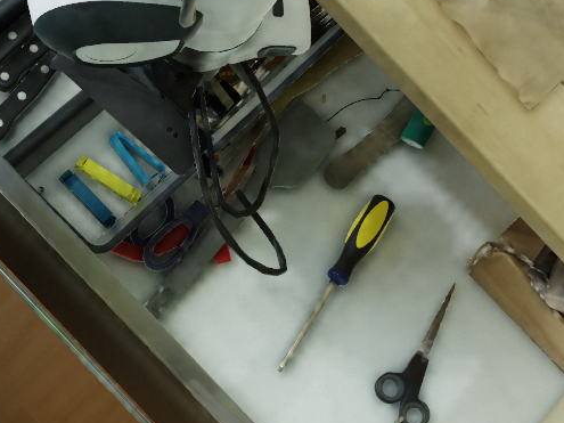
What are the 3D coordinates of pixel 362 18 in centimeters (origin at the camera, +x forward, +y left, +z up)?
(90.9, -6.6, 15.6)

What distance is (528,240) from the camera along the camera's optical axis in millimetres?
1069

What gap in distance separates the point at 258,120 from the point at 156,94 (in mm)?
228

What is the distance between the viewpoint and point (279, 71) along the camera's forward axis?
1.09 m

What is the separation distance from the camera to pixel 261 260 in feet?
3.38

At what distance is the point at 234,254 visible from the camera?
3.359 ft

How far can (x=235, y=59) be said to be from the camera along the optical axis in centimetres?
84.5

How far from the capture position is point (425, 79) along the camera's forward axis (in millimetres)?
910

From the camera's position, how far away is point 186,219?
1.00 m

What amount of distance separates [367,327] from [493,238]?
0.548ft

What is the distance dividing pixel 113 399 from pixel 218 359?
711 millimetres

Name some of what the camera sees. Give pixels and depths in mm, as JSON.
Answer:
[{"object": "black scissors", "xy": [408, 380], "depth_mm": 1030}, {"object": "blue clip", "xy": [120, 139], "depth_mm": 1014}]

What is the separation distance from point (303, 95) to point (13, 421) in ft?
2.58

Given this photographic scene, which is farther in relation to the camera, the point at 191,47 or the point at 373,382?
the point at 373,382

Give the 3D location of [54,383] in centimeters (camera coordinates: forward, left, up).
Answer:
(163.9, 34.1, -25.8)

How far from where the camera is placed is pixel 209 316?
1.00 m
